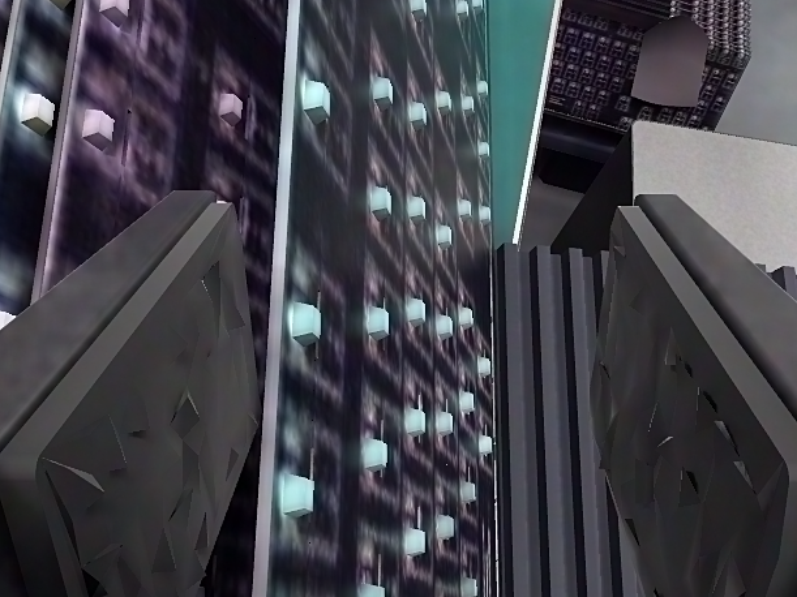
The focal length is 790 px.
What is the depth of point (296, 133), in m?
0.090
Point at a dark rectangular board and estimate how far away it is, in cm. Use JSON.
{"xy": [397, 39], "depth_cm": 13.6}
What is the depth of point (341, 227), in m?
0.102
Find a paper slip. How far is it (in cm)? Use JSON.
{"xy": [671, 73], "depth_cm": 92.1}
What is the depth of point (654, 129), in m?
0.820
